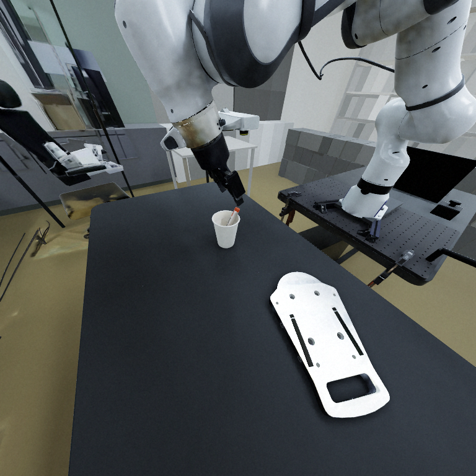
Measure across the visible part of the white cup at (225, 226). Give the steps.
Real size ≈ 12.7 cm
Opposite edges: (225, 210), (225, 247)
Size in pixels = 247 − 210 = 37 px
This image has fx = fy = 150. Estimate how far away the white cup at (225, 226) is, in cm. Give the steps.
Distance = focal length × real size ÷ size in pixels = 150 × 12.7 ÷ 37 = 51.5 cm
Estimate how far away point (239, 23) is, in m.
0.158
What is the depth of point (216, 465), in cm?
22.4
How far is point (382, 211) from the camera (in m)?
0.690
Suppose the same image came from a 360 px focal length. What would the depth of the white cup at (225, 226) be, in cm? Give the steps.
Distance = focal length × real size ÷ size in pixels = 360 × 12.7 ÷ 37 = 123.6 cm
